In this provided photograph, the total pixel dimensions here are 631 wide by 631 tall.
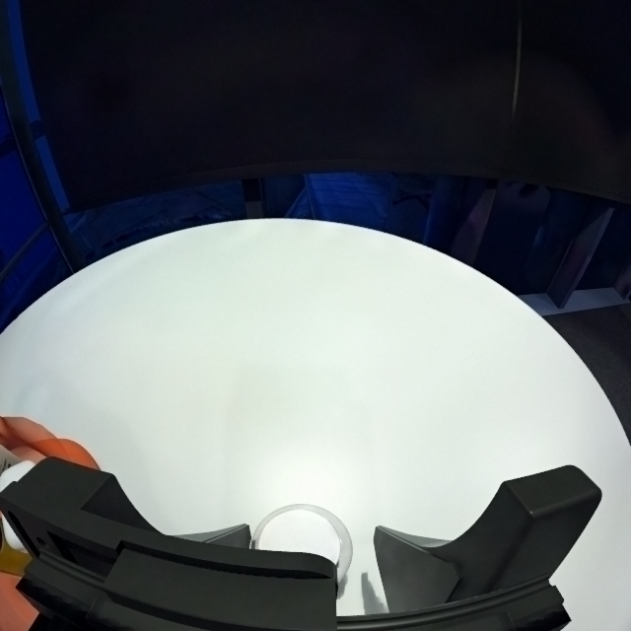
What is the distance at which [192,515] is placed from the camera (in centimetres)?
20.5

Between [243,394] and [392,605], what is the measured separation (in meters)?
0.230

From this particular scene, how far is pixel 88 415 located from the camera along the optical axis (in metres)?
0.261

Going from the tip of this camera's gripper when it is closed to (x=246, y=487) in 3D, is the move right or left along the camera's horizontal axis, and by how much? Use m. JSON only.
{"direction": "left", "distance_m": 0.053}

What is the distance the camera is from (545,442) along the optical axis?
9.41 inches

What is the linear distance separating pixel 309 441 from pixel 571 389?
0.990 ft

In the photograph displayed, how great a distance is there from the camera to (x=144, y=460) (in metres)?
0.235

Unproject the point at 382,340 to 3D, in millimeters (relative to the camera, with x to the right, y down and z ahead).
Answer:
(72, 27, 339)

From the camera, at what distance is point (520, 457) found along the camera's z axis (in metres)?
0.232

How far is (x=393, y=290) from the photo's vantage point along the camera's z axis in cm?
39.9

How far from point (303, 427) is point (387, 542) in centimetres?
16.8

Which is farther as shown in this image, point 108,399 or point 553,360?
point 553,360

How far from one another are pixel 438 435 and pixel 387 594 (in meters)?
0.182

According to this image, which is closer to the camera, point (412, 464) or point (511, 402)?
point (412, 464)

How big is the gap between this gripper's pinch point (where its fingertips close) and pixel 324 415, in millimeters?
146

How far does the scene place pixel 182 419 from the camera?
0.268 metres

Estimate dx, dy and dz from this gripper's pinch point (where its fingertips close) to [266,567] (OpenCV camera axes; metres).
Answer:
(-0.004, -0.076, -0.100)

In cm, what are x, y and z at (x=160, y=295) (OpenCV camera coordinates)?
(-21.0, -2.7, 39.5)

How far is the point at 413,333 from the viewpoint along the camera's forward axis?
34.6 centimetres

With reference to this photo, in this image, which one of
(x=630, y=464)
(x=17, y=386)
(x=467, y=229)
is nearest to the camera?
(x=630, y=464)

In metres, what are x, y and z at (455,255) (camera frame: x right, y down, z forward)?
(0.725, -0.308, 1.519)

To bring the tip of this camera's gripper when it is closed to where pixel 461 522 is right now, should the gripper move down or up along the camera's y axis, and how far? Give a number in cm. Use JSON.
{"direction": "down", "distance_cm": 5.8}

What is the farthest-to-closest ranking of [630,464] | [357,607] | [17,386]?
[17,386] > [630,464] > [357,607]

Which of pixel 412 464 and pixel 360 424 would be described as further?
pixel 360 424

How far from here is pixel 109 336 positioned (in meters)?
0.341

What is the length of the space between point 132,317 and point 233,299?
137mm

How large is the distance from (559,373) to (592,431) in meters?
0.083
